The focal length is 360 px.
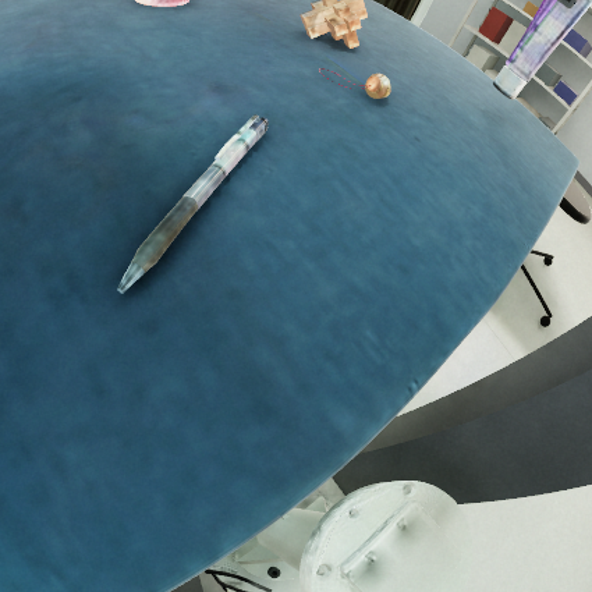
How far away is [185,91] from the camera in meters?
0.215

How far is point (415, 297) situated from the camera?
183 mm

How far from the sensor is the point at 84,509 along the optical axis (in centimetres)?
9.4

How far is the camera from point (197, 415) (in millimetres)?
124

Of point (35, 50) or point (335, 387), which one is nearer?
point (335, 387)

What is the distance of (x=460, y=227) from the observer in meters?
0.228

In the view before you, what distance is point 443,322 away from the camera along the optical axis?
18.1 cm

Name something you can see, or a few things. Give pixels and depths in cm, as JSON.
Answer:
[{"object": "wooden burr puzzle", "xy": [347, 13], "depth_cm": 29.8}]

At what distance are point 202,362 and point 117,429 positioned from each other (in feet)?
0.135

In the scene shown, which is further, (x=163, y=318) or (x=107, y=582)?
(x=163, y=318)

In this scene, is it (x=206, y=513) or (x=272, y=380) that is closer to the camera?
(x=206, y=513)

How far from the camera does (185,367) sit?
13.1 centimetres

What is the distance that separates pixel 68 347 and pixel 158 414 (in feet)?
0.140

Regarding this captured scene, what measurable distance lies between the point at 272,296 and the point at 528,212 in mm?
265

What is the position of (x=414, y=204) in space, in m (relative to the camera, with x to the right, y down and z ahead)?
(0.078, -0.059, 0.224)

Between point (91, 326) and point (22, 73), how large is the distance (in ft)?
0.739

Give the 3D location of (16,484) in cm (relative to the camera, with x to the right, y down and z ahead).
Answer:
(-9.5, 6.8, 8.8)

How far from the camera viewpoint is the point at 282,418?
0.436 ft
